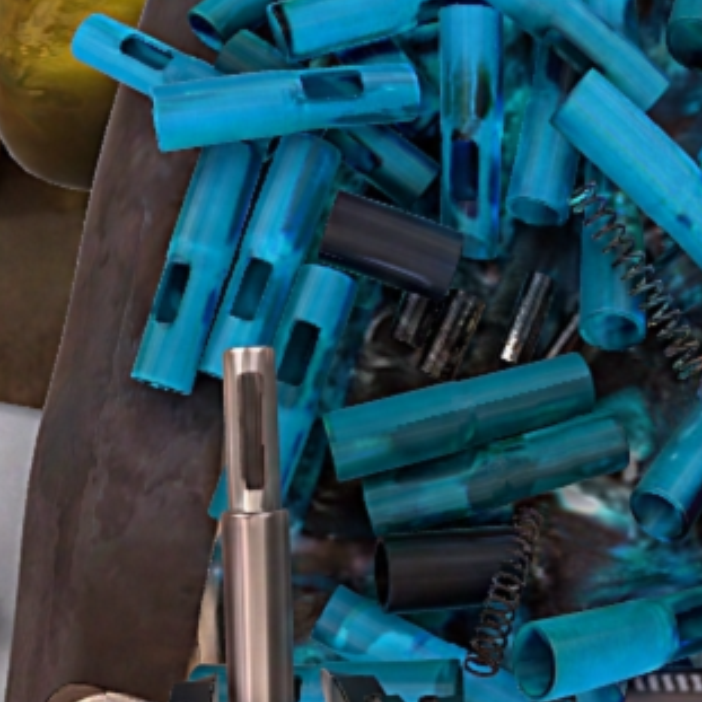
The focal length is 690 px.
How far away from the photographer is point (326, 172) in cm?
30.4

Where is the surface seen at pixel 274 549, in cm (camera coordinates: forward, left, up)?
(19.6, 2.2, -5.9)

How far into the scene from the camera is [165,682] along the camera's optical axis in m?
0.28

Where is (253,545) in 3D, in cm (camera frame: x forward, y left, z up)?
(19.4, 2.8, -5.7)

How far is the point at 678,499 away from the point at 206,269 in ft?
0.71

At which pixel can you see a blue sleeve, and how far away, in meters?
(226, 208), 0.296 meters

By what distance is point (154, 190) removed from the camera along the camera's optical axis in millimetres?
325

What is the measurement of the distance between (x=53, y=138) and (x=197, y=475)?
596mm

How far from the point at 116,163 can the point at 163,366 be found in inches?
5.01

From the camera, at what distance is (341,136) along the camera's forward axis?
1.103 feet

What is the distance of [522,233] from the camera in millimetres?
331

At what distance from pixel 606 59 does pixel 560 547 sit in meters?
0.21

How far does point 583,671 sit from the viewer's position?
0.21 m

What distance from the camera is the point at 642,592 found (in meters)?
0.29

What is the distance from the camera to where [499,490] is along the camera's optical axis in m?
0.28
